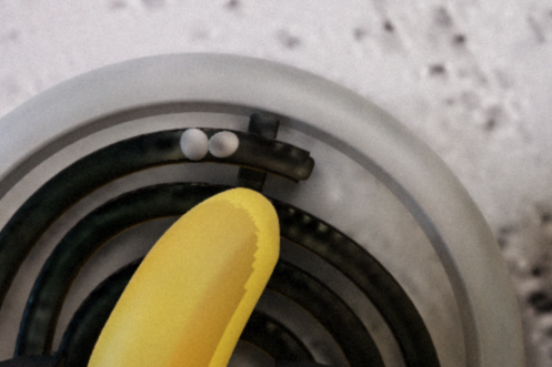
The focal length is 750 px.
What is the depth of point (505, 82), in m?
0.162
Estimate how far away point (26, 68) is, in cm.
16.2
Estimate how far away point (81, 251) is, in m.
0.145
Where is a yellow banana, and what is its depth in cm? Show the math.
Pixel: (178, 285)
Edges: (112, 312), (231, 354)
Size in the image = sqrt((231 - 112)^2 + (354 - 312)^2) = 126 px
True size ≈ 2.2 cm
Depth = focal length * true size / size in the image = 750 * 2.2 / 126 = 13.1 cm
